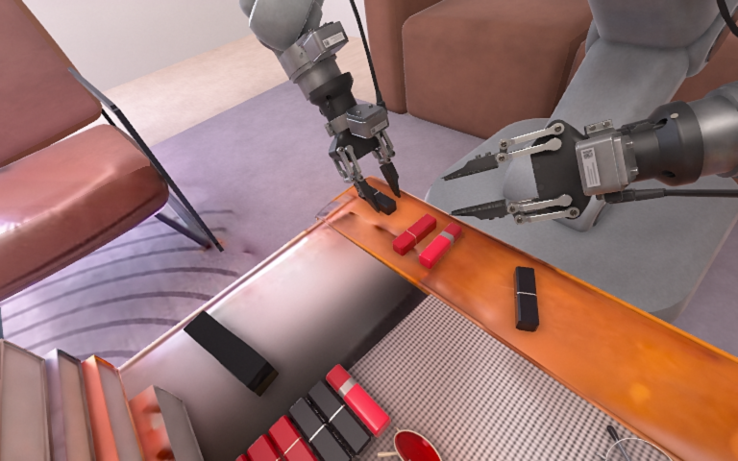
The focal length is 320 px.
> The black lipstick at column 524, row 311: how much farther than the book at column 167, row 443?
0.069 m.
> Point column 421, row 70: how much farther than point column 630, row 88?
0.735 m.
> Point column 701, row 248: how much farther than the black box at column 258, row 371?
0.269 m.
> Point column 303, row 22: how much farther than point column 553, row 164?
0.105 m.
> Looking at this photo, what's the depth of point column 700, row 140?
0.233 m.
> Report the depth value at point column 629, row 133.
0.264 m.
> Estimate the true distance between the black box at column 258, row 371 and the black lipstick at column 524, row 311.
0.292 m.
